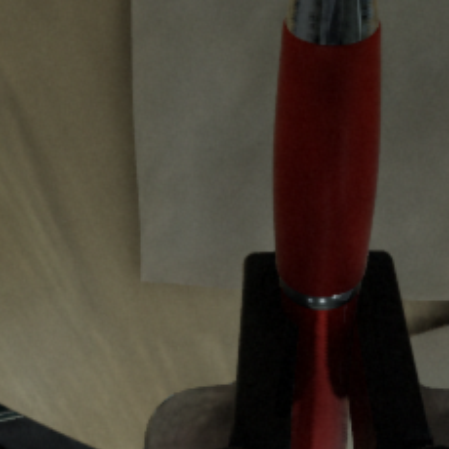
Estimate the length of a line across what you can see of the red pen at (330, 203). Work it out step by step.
True size ≈ 1.2 cm
Edges: (273, 202), (374, 205)
Size in pixels = √((374 − 273)² + (205 − 202)²) = 101 px
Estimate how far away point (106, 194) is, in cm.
22.3
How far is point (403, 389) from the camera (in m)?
0.094
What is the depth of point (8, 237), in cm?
23.4
